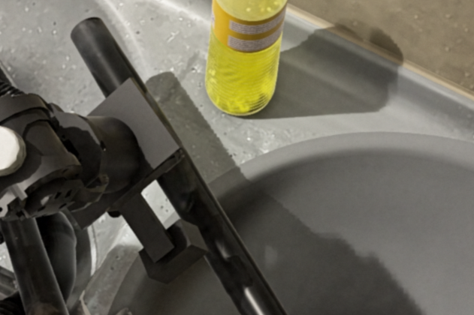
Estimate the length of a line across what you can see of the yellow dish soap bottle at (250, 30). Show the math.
Physical span ≈ 6.1 cm
Edges: (210, 25), (281, 34)
Span in pixels = √((281 - 210)² + (34 - 25)²) = 72 px
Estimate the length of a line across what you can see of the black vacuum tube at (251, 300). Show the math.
Physical span ≈ 3.1 cm
Edges: (237, 310), (271, 288)
Span in pixels = √((271 - 237)² + (310 - 288)²) = 40 px
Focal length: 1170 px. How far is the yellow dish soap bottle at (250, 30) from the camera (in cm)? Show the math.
Depth = focal length × physical span / span in pixels = 1170 × 6.1 / 72 = 99.1 cm
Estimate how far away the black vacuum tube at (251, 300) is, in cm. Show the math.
Depth = focal length × physical span / span in pixels = 1170 × 3.1 / 40 = 90.7 cm
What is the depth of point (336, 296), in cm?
119.1
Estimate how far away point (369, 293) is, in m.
1.193
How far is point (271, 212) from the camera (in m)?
1.118
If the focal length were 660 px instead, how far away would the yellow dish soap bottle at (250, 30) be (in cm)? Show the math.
Depth = focal length × physical span / span in pixels = 660 × 6.1 / 72 = 55.9 cm
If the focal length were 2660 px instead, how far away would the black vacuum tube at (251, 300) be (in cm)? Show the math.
Depth = focal length × physical span / span in pixels = 2660 × 3.1 / 40 = 206.2 cm
